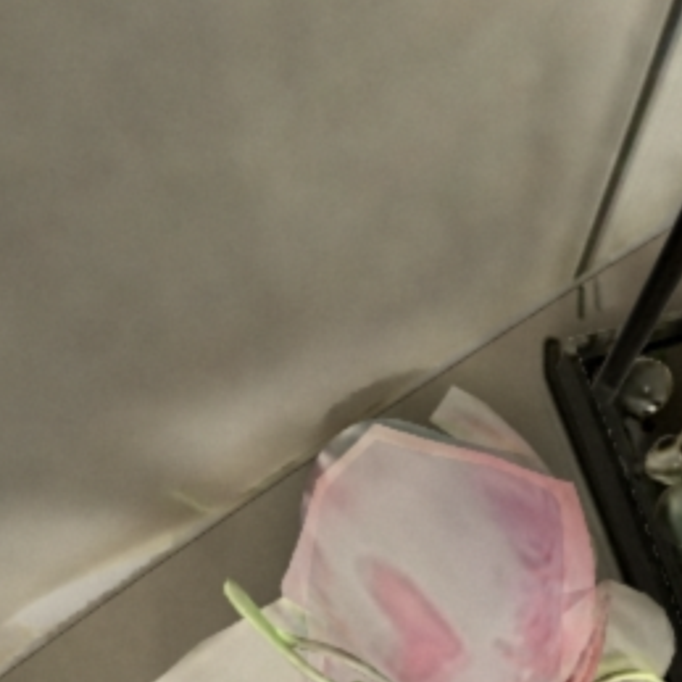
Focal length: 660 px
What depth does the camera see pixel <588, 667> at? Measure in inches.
4.1
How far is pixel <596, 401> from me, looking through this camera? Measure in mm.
150
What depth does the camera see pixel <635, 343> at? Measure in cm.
12.9
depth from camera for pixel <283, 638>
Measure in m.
0.094
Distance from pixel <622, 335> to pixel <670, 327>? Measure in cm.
4.5
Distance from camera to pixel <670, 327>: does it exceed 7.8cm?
Yes
